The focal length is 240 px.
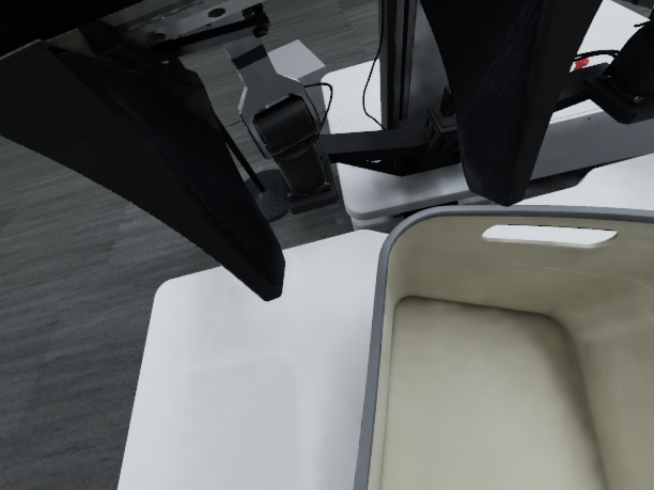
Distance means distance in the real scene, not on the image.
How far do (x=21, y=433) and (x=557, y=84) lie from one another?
199.1cm

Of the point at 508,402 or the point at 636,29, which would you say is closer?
the point at 508,402

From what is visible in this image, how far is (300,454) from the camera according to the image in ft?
1.05

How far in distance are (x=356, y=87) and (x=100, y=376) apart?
1708mm

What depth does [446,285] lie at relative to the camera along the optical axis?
298 millimetres

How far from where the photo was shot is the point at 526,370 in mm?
297

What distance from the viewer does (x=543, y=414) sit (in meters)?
0.28

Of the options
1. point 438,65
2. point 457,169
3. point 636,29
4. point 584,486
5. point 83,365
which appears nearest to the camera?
point 584,486

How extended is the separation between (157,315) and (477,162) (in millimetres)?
519

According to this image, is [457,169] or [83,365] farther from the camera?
[83,365]

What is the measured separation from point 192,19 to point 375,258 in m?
0.38

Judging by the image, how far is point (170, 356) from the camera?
0.41 meters

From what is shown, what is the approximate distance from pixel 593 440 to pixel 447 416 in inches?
5.63

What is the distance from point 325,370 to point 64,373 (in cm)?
162.2

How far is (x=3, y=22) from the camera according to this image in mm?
49

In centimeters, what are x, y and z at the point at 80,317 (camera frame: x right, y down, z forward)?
(-131.5, 37.2, 140.9)

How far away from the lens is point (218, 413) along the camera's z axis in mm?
358

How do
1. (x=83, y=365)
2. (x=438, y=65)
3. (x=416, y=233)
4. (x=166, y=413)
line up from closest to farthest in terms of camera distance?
(x=416, y=233) → (x=166, y=413) → (x=438, y=65) → (x=83, y=365)

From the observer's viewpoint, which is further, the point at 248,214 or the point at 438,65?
the point at 438,65

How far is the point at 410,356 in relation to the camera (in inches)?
13.02

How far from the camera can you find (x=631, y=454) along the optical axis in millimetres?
223

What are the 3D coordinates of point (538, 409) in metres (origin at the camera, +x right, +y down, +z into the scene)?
(0.242, 0.183, 0.282)

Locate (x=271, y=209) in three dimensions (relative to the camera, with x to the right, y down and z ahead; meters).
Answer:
(-0.311, -0.222, 1.420)
